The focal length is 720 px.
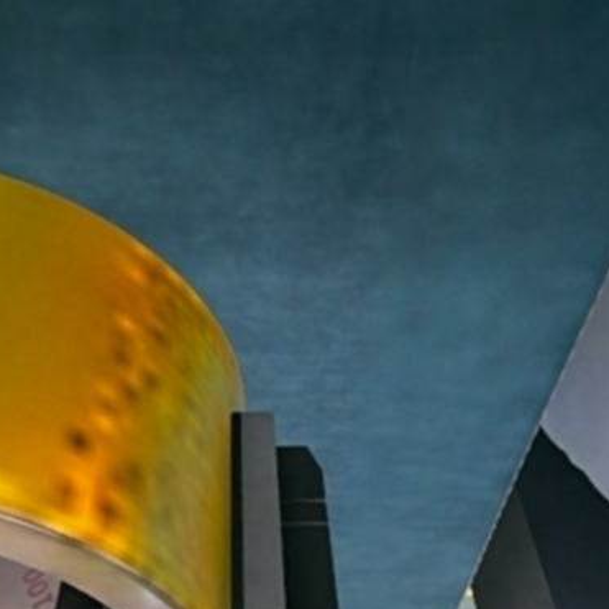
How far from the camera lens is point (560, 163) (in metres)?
0.208

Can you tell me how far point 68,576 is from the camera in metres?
0.067

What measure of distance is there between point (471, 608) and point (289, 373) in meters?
1.756

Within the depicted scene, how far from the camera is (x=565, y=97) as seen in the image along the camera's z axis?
197mm

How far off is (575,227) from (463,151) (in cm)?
4.3

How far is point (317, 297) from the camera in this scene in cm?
23.0

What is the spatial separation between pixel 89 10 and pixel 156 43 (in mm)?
17

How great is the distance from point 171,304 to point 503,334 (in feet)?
0.538

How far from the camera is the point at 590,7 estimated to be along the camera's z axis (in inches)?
7.27

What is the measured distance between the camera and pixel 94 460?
7.2 cm

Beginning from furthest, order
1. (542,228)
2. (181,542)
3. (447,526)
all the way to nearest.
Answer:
(447,526)
(542,228)
(181,542)

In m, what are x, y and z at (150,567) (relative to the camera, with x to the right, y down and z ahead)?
(-0.016, 0.027, 0.070)

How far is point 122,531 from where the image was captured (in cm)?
6.9

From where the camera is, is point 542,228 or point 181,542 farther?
point 542,228

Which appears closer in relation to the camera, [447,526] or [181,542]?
[181,542]

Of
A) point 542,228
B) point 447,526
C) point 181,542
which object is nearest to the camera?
point 181,542

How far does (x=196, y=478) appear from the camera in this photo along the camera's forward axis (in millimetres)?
87

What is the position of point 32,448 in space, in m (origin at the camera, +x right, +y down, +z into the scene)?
(-0.027, 0.014, 0.067)

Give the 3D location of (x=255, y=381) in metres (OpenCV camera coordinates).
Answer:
(-0.018, 0.028, 0.250)

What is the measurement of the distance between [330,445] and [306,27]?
0.149m

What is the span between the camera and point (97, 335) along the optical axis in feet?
0.277
